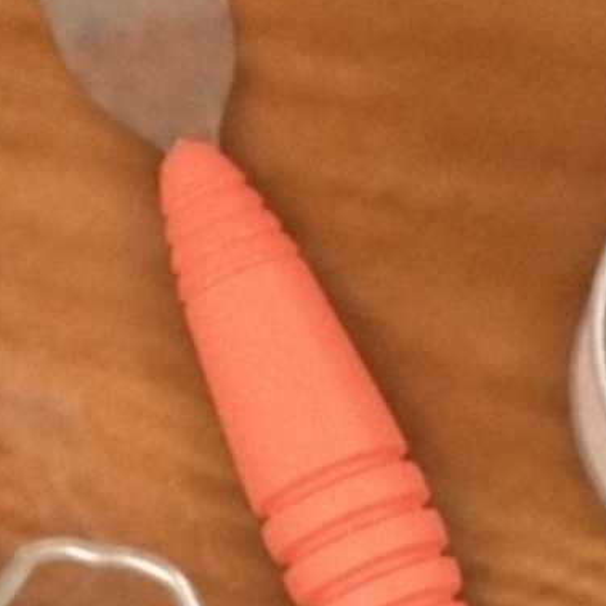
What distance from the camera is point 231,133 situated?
56.6cm

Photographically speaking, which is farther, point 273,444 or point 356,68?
point 356,68

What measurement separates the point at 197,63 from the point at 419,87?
1.34 inches

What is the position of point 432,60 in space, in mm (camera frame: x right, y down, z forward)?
(20, -37, 570)

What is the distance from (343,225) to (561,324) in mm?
36

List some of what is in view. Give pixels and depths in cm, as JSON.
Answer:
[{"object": "fork", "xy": [343, 483], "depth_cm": 53.0}]

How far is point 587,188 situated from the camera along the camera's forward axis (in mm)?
565

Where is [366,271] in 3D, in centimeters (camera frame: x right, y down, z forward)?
(1.0, -0.5, 56.1)

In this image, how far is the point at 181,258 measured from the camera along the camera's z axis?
0.547 metres

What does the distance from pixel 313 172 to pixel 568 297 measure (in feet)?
0.141

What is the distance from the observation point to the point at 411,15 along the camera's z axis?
22.53 inches

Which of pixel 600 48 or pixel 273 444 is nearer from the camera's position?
pixel 273 444

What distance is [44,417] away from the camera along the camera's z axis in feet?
1.816

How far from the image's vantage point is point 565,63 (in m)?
0.570

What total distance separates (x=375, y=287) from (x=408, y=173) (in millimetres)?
19

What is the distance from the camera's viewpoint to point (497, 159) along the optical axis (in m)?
0.566

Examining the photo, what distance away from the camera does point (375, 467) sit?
20.98 inches
